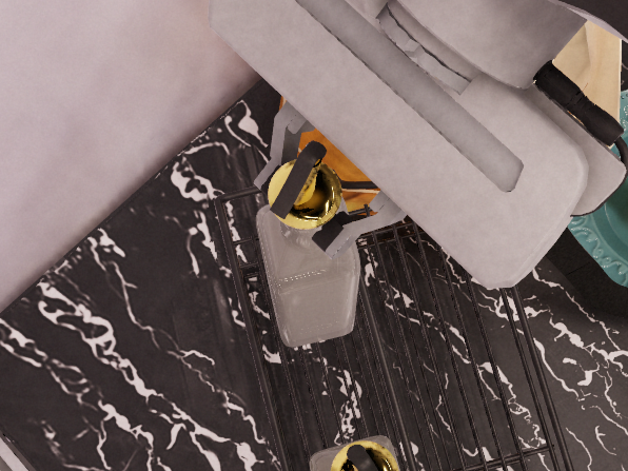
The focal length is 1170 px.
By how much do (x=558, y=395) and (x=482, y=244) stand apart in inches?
20.14

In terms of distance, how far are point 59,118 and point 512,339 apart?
0.429m

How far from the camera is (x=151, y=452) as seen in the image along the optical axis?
0.995 metres

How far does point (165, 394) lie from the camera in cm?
100.8

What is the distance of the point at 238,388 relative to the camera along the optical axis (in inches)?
39.74

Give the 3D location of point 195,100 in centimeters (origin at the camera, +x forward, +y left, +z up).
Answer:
(105.5, 10.7, 12.1)

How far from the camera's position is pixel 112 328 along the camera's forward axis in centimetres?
102.4

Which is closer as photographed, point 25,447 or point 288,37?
point 288,37

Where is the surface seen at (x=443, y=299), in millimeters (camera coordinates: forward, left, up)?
(1029, -112, -56)

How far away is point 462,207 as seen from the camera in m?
0.532

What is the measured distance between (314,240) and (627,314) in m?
0.488

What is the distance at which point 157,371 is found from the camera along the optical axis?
1.014 meters

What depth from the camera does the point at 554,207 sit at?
1.692 feet

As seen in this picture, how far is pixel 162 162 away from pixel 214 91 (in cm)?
8.8

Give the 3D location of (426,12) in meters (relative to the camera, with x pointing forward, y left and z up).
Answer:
(0.500, -0.047, 0.094)

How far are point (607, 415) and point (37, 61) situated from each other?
1.824 ft

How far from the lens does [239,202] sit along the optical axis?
1054 mm

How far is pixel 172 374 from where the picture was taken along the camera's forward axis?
3.323ft

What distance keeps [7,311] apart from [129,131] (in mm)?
198
